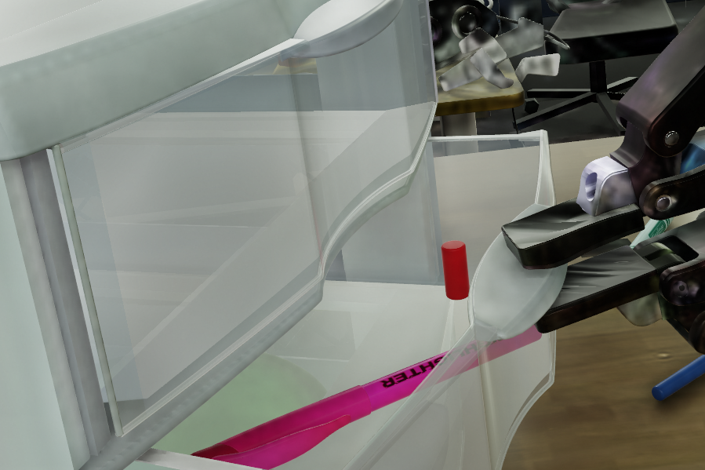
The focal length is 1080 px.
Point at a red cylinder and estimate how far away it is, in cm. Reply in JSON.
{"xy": [455, 262], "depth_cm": 44.7}
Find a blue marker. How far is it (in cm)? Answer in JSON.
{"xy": [668, 391], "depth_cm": 61.7}
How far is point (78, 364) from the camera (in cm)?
23.2
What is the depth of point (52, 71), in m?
0.215
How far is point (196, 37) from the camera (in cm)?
25.0
